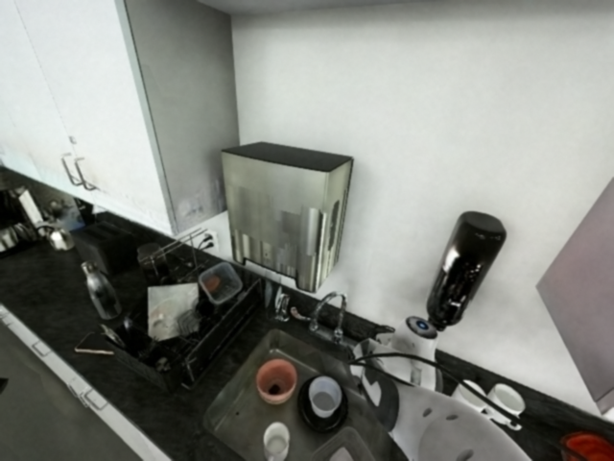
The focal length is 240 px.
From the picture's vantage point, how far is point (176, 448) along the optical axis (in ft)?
2.123

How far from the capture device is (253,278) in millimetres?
1026

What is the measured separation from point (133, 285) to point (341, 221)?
1.062 meters

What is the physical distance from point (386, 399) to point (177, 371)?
0.639 meters

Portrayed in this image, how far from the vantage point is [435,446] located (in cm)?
25.2

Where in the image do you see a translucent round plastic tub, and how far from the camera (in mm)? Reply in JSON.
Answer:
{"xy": [323, 405], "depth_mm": 882}

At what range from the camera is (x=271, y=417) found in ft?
2.779

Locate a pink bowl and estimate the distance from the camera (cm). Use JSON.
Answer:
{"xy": [265, 372], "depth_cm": 92.7}

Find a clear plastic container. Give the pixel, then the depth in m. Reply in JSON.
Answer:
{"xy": [216, 288], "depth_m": 1.023}

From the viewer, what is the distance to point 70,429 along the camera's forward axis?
1339 millimetres

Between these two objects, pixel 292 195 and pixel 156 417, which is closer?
pixel 292 195

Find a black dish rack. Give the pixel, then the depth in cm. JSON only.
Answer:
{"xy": [212, 334], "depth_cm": 78.7}

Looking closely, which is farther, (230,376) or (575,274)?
(230,376)

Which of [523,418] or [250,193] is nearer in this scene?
[250,193]

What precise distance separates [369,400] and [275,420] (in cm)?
62.5

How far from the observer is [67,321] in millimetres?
962

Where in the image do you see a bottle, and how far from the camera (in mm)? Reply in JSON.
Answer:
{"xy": [108, 307], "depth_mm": 958}

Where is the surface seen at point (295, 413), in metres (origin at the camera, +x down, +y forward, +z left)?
(0.661, 0.864, 0.040)

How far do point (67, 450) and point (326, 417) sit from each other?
1481 mm

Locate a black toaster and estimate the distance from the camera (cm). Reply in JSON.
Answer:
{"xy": [114, 240], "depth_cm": 116.0}

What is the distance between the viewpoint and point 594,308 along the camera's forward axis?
1.421 feet

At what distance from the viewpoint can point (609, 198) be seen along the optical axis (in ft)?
1.551

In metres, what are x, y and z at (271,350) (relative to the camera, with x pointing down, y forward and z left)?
(0.524, 1.049, 0.158)
